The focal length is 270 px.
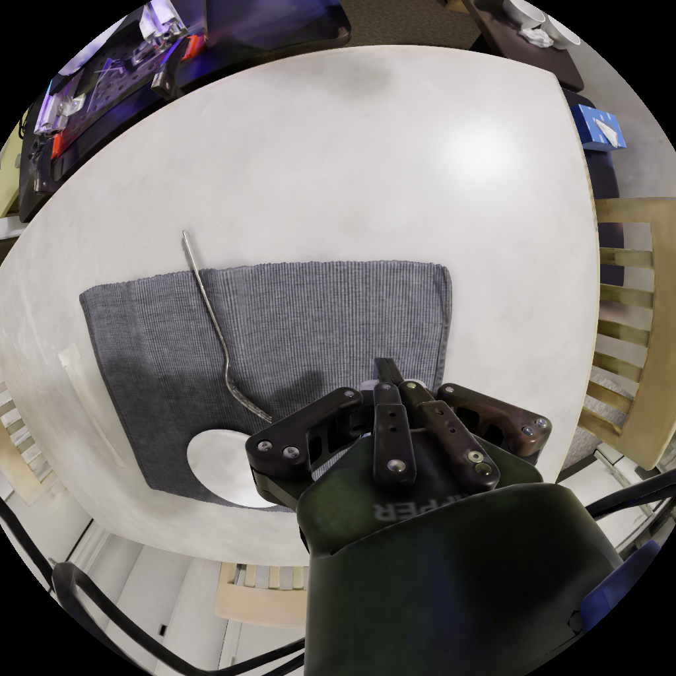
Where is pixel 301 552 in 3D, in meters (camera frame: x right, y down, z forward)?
(-0.067, 0.391, 0.371)

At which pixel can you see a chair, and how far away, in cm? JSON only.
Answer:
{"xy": [248, 599], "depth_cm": 37.4}

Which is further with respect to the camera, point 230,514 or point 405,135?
point 230,514

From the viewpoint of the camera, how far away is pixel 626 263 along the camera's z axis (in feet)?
0.680

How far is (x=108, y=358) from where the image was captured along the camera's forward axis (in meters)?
0.242

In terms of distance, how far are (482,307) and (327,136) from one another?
0.690 ft

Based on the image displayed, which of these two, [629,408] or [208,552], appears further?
[208,552]

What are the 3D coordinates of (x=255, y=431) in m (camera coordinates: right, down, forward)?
(-0.090, 0.102, 0.268)

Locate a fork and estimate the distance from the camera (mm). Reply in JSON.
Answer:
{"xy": [229, 377], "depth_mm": 236}

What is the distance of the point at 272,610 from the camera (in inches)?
13.80

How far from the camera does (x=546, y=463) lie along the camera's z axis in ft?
1.020

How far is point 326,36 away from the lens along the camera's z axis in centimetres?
15.1

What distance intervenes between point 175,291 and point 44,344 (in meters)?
0.324

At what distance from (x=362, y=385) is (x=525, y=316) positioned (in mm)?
213

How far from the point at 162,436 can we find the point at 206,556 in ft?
1.295

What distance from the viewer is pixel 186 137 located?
173 millimetres

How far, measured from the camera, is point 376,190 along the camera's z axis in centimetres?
19.7

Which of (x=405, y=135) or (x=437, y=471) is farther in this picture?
(x=405, y=135)

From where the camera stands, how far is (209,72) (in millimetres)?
162
